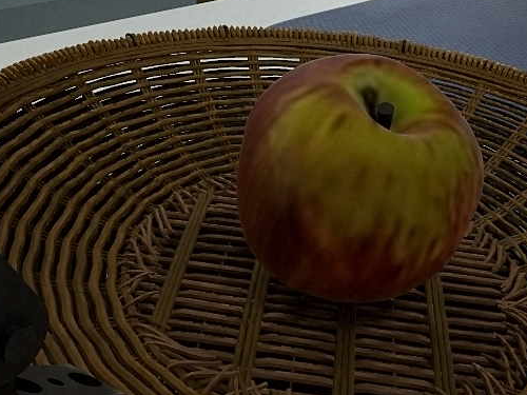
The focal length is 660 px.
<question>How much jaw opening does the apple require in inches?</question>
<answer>2.8 in</answer>
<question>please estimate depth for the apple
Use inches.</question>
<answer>6.8 in</answer>
